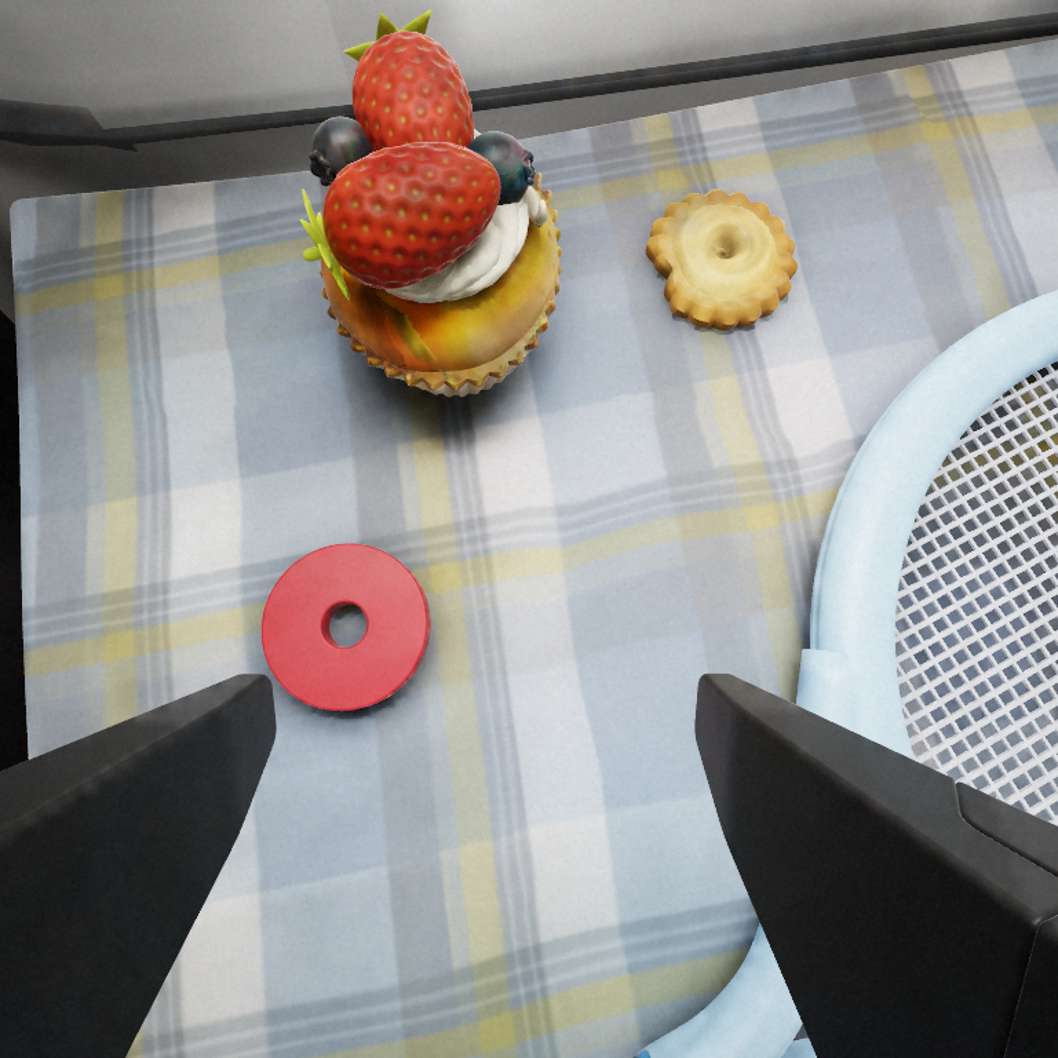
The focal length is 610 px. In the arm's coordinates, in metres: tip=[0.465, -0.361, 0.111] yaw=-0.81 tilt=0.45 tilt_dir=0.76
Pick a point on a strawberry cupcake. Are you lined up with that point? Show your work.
Strawberry cupcake: pixel (459, 226)
Spot straight below the gripper: (497, 682)
Offset right in the picture ≈ -0.007 m
Offset up in the picture ≈ 0.092 m
Picture right, in the arm's axes = (cos(yaw), sin(yaw)) = (cos(-0.81), sin(-0.81)) = (0.689, -0.724)
Picture up, in the arm's axes = (-sin(yaw), cos(yaw)) = (0.724, 0.689)
Move = offset right · picture right + offset up · picture up = -0.007 · (0.689, -0.724) + 0.092 · (0.724, 0.689) = (0.062, 0.068) m
New position = tip + move = (0.465, -0.361) + (0.062, 0.068) = (0.527, -0.293) m
Length of the move = √(0.062² + 0.068²) = 0.092 m
Lined up (within 0.02 m)? 0.092 ≥ 0.02, so no
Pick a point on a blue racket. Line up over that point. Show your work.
Blue racket: pixel (856, 586)
Spot straight below the gripper: (497, 682)
Offset right in the picture ≈ 0.090 m
Offset up in the picture ≈ 0.025 m
Picture right, in the arm's axes = (cos(yaw), sin(yaw)) = (cos(-0.81), sin(-0.81)) = (0.689, -0.724)
Picture up, in the arm's axes = (-sin(yaw), cos(yaw)) = (0.724, 0.689)
Move = offset right · picture right + offset up · picture up = 0.090 · (0.689, -0.724) + 0.025 · (0.724, 0.689) = (0.080, -0.048) m
New position = tip + move = (0.465, -0.361) + (0.080, -0.048) = (0.545, -0.409) m
Length of the move = √(0.080² + (-0.048)²) = 0.093 m
Lined up before moving (within 0.02 m)? 0.093 ≥ 0.02, so no
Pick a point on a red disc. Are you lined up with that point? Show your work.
Red disc: pixel (298, 627)
Spot straight below the gripper: (497, 682)
Offset right in the picture ≈ -0.052 m
Offset up in the picture ≈ 0.015 m
Picture right, in the arm's axes = (cos(yaw), sin(yaw)) = (cos(-0.81), sin(-0.81)) = (0.689, -0.724)
Picture up, in the arm's axes = (-sin(yaw), cos(yaw)) = (0.724, 0.689)
Move = offset right · picture right + offset up · picture up = -0.052 · (0.689, -0.724) + 0.015 · (0.724, 0.689) = (-0.025, 0.048) m
New position = tip + move = (0.465, -0.361) + (-0.025, 0.048) = (0.440, -0.313) m
Length of the move = √((-0.025)² + 0.048²) = 0.054 m
Lined up (within 0.02 m)? 0.054 ≥ 0.02, so no
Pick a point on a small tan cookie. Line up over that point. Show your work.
Small tan cookie: pixel (728, 281)
Spot straight below the gripper: (497, 682)
Offset right in the picture ≈ 0.067 m
Offset up in the picture ≈ 0.116 m
Picture right, in the arm's axes = (cos(yaw), sin(yaw)) = (cos(-0.81), sin(-0.81)) = (0.689, -0.724)
Picture up, in the arm's axes = (-sin(yaw), cos(yaw)) = (0.724, 0.689)
Move = offset right · picture right + offset up · picture up = 0.067 · (0.689, -0.724) + 0.116 · (0.724, 0.689) = (0.130, 0.031) m
New position = tip + move = (0.465, -0.361) + (0.130, 0.031) = (0.595, -0.330) m
Length of the move = √(0.130² + 0.031²) = 0.134 m
Lined up before moving (within 0.02 m)? 0.134 ≥ 0.02, so no
